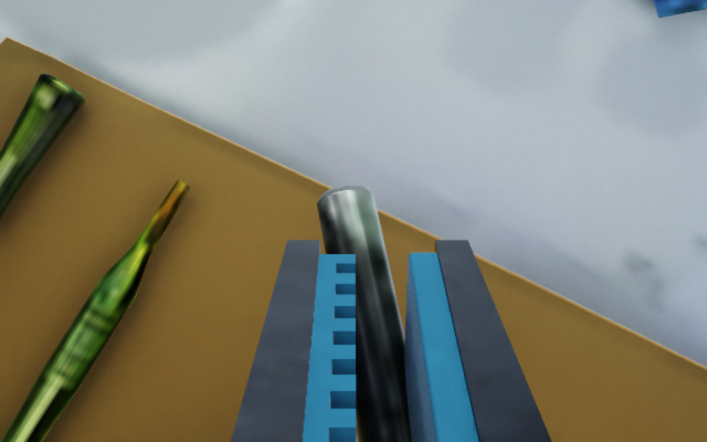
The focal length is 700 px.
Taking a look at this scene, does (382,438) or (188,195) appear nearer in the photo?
(382,438)

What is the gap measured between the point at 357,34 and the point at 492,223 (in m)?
0.06

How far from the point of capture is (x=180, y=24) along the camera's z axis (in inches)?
6.99

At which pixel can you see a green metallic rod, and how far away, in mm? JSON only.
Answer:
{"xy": [62, 107], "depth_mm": 145}

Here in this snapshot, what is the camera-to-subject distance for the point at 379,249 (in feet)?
0.27

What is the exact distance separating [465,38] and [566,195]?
47 millimetres

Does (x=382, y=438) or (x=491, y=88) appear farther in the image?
(x=491, y=88)

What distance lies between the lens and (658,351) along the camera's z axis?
5.71 inches

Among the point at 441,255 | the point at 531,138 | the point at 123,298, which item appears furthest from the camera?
the point at 531,138

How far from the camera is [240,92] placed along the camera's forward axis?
0.573 ft

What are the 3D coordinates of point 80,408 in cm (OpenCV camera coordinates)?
(-5.6, 3.9, 14.4)

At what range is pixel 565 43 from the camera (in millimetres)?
176

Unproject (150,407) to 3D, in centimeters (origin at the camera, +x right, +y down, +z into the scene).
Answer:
(-4.2, 3.8, 14.4)

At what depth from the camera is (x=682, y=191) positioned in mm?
170

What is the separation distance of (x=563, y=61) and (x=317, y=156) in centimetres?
6.7

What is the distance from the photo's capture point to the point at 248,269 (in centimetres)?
14.8

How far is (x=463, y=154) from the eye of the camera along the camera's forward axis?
17.2 centimetres
